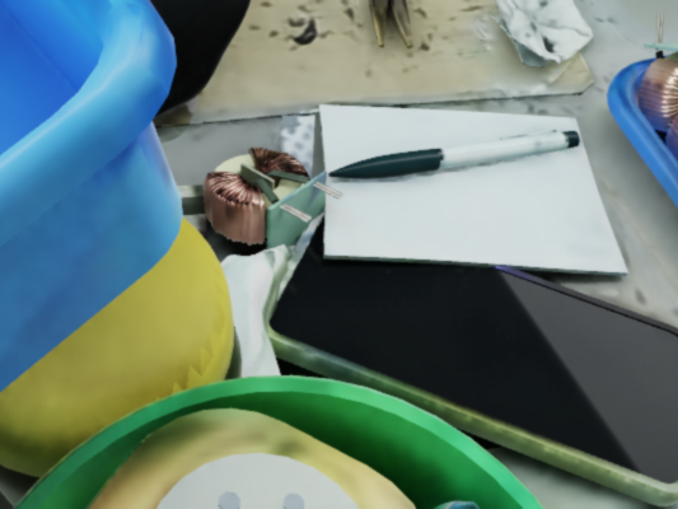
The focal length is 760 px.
- Check which of the blue tray near (658, 152) and the pliers near (393, 9) is farther from the camera. Use a full sentence.
- Given the blue tray near (658, 152) and the pliers near (393, 9), the farther one from the lens is the pliers.
- Please report the distance between the lens and point (202, 283). In centimeters, please. Use a full sentence.
- From where the picture was taken, point (202, 283) is about 19.5 cm away.
- How far back from the coil near (265, 205) is the pen near (498, 150) along the optical axis? In centimeters, please. Use a full sentence.
- Subtracting the depth of the coil near (265, 205) from that of the pen near (498, 150) gives 5.6 cm.
- Find the distance between the black phone near (389, 327) and the camera. In centimeters, please. Use a full sentence.
- The estimated depth of the black phone near (389, 327) from the camera is 28.5 cm.
